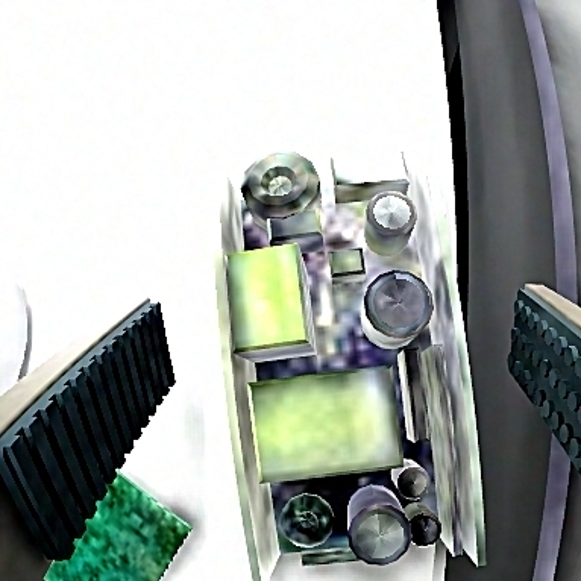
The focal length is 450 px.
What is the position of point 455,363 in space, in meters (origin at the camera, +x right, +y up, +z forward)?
(0.035, -0.015, 0.090)

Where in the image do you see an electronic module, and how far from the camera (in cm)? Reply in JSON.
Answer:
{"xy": [337, 296], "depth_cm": 11.7}

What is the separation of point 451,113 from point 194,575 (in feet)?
1.202

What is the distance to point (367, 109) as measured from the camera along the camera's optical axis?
0.137 meters

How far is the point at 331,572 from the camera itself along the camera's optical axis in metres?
0.104

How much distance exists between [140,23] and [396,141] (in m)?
0.120

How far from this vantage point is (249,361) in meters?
0.111

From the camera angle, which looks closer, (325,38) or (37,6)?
(325,38)

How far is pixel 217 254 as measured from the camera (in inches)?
3.89

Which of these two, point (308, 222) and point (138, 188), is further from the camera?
point (138, 188)

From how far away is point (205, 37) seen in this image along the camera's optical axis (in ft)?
0.506

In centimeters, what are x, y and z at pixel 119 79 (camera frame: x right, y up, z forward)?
(-6.5, 8.4, 15.5)

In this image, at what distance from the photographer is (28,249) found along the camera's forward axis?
141 mm

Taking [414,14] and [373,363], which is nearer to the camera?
[373,363]

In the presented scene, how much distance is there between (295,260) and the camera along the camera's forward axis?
96 mm

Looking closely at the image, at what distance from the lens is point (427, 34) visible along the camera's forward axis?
0.472 ft

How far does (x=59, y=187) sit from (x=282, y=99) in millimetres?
81

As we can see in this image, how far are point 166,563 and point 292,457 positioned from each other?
58 mm
